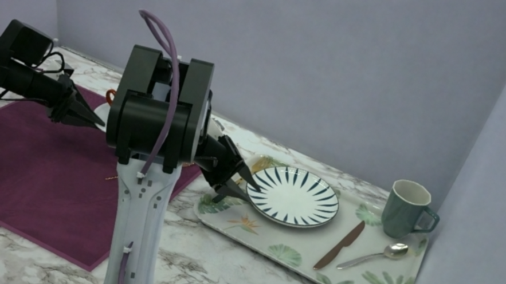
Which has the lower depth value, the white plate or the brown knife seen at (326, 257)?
brown knife

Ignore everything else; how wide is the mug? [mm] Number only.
105

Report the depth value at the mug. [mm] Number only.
1052

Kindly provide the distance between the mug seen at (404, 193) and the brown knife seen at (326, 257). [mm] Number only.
245

